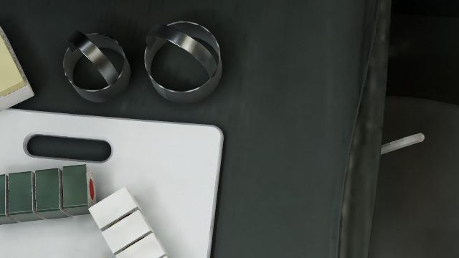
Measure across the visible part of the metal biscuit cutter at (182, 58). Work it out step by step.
Physical span ≈ 7.5 cm
Opposite edges: (177, 21), (188, 103)
Apparent span = √((188 − 177)² + (103 − 21)²) = 83 px
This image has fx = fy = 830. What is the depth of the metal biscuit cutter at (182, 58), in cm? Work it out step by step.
Distance = focal length × physical span ÷ apparent span = 830 × 7.5 ÷ 83 = 75.0 cm
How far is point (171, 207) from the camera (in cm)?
73.5
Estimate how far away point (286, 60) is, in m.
0.778
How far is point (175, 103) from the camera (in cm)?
77.1
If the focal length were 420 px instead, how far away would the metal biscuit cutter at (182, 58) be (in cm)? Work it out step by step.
Distance = focal length × physical span ÷ apparent span = 420 × 7.5 ÷ 83 = 38.0 cm
